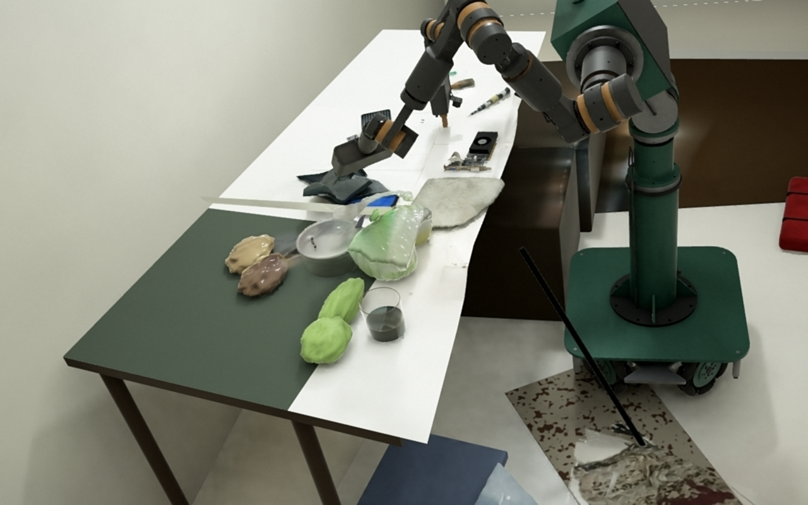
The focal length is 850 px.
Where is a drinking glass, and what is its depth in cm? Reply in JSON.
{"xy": [387, 315], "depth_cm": 168.1}
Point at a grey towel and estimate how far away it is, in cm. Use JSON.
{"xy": [456, 192], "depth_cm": 209.2}
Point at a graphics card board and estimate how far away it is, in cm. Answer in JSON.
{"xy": [474, 160], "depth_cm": 222.6}
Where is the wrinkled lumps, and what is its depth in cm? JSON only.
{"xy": [258, 262], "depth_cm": 198.6}
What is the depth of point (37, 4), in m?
1.856
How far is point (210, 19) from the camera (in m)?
2.535
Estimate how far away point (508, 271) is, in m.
2.764
